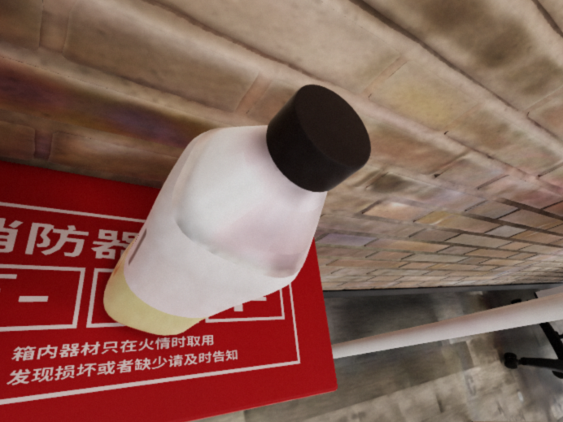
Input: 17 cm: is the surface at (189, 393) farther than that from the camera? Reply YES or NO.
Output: YES
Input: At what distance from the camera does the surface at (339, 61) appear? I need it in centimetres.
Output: 23.1 cm
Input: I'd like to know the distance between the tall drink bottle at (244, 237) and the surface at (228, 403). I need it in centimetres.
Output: 21.5 cm
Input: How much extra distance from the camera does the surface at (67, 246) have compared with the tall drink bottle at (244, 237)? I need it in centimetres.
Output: 13.9 cm
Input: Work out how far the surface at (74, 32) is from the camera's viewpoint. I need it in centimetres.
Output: 19.5 cm
